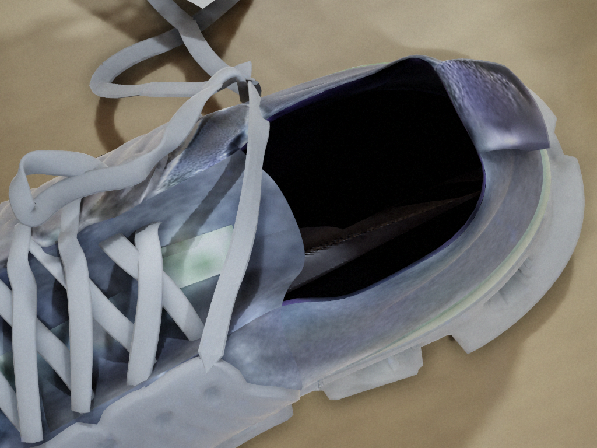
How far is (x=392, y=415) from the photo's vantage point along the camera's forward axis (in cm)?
40.4

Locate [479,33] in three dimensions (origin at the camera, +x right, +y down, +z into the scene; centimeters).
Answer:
(5.8, -6.1, 42.6)

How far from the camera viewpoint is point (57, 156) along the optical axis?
0.971 ft

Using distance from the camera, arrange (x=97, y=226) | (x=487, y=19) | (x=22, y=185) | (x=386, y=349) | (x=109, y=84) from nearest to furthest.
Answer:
(x=22, y=185) → (x=97, y=226) → (x=386, y=349) → (x=109, y=84) → (x=487, y=19)

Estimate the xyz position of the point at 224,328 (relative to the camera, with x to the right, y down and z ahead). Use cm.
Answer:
(-1.7, 2.4, 30.7)

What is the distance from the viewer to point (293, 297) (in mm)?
383

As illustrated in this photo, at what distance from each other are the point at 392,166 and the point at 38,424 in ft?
0.417

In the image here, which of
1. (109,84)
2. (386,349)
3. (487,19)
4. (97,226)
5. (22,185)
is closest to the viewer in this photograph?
(22,185)

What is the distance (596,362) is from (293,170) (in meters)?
0.111

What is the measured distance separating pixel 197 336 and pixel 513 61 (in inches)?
6.44

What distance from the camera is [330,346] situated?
32.9 centimetres

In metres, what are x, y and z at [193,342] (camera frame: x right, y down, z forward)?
(-0.025, 0.028, 0.315)

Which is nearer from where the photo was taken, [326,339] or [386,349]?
[326,339]

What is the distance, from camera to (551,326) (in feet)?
1.343

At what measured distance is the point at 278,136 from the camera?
1.276 feet

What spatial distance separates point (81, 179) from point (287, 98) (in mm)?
61

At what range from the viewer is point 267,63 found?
42.4 centimetres

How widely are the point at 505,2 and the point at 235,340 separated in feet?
0.569

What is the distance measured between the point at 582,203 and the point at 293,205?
85mm

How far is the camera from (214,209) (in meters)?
0.331

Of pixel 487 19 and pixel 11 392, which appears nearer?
pixel 11 392

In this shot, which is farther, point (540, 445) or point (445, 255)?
point (540, 445)

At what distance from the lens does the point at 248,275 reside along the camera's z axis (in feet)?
1.094
